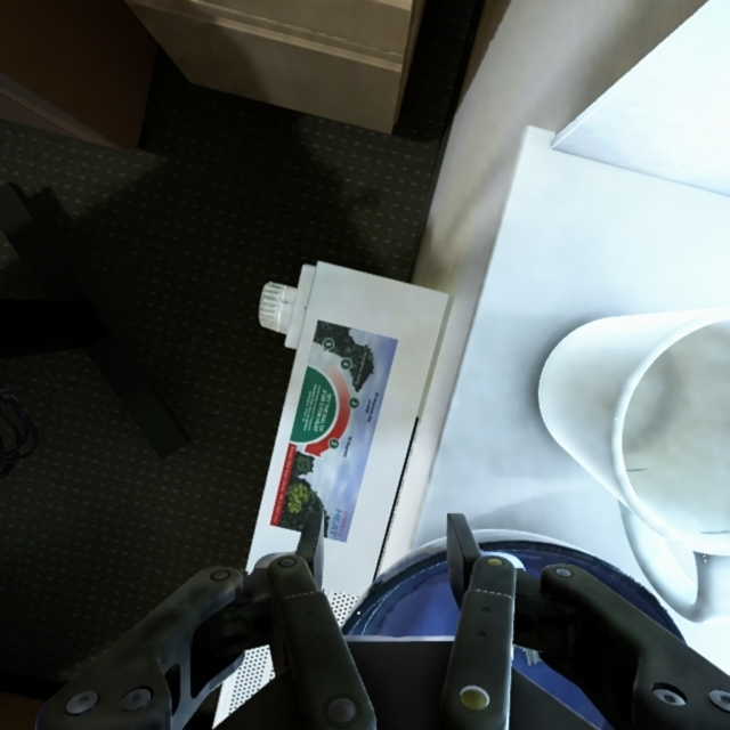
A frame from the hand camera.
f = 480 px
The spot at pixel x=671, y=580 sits 13.9 cm from the gripper's fingertips.
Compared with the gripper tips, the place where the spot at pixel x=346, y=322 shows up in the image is higher.
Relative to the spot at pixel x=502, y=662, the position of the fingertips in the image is higher.
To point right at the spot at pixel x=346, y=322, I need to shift 2.5 cm left and 7.9 cm up.
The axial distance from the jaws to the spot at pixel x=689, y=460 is 5.0 cm.
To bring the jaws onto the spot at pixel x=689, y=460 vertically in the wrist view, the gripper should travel 1.5 cm up.
